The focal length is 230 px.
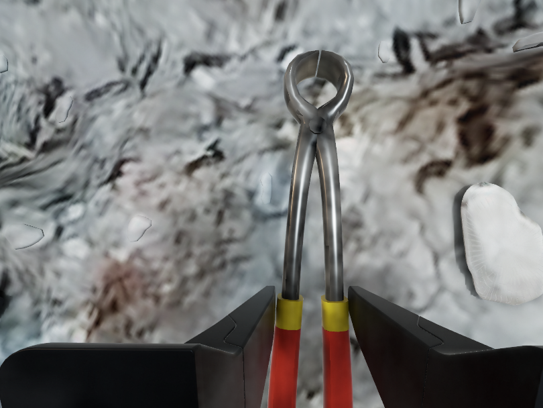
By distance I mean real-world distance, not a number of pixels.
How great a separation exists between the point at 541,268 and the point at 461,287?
0.04 meters

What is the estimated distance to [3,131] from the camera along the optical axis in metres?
0.20

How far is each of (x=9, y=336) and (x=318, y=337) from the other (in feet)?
0.68

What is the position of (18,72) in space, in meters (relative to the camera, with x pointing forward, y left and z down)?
(0.194, 0.192, -0.100)

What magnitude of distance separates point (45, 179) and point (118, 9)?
12.8 cm

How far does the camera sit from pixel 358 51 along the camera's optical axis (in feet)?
0.56

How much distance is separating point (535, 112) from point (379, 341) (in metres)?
0.16

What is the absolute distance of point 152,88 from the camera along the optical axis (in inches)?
7.01

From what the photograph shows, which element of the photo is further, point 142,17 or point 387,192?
point 142,17

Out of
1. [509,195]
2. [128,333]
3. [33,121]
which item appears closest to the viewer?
[509,195]

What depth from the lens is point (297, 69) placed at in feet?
0.35

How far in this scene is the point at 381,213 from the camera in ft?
0.47

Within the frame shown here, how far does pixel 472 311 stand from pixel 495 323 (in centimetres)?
1.4

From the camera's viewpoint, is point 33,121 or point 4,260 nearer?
point 4,260

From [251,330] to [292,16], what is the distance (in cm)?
20.0

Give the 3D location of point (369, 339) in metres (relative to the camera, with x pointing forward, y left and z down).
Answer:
(0.075, -0.035, 0.048)

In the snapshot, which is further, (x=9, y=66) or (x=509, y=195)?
(x=9, y=66)

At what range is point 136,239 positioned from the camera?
0.508ft

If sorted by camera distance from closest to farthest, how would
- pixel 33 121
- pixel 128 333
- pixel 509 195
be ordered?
pixel 509 195 → pixel 128 333 → pixel 33 121

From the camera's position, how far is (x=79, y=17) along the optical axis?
178 mm

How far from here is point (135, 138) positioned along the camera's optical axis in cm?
17.0

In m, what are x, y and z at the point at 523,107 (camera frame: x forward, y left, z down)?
(0.123, -0.144, -0.055)

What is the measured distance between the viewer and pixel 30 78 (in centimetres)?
19.2
